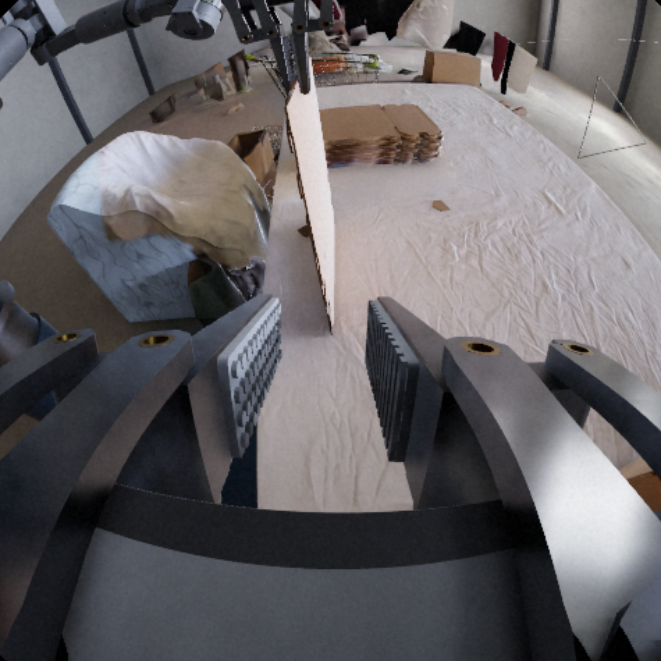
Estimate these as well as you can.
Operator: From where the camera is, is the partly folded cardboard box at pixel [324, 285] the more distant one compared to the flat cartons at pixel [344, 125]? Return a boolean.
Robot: False
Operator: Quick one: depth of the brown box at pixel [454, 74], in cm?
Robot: 101.4 centimeters
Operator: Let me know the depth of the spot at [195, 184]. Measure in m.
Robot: 1.162 meters
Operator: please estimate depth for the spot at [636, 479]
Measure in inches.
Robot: 6.5 inches
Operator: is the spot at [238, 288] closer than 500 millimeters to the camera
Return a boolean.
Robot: False
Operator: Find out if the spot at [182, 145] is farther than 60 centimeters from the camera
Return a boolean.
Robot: True
